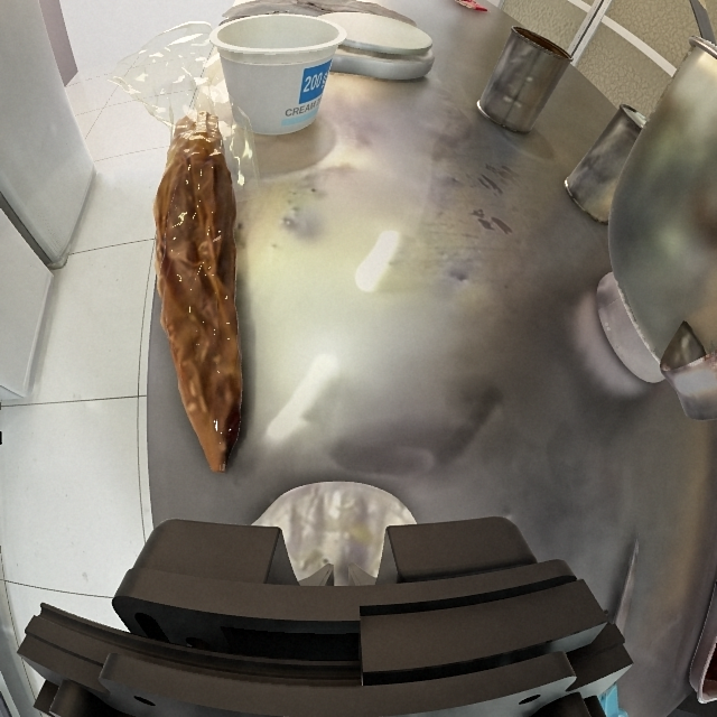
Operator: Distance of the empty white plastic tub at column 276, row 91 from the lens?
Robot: About 20.2 cm
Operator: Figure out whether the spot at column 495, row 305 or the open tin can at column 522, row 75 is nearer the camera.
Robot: The spot at column 495, row 305
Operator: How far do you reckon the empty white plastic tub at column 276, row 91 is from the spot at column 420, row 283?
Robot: About 16.8 cm
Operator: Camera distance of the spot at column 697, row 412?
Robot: About 9.7 cm
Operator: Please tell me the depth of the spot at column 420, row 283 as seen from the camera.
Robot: About 21.3 cm
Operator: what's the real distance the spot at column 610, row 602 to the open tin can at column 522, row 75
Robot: About 42.9 cm
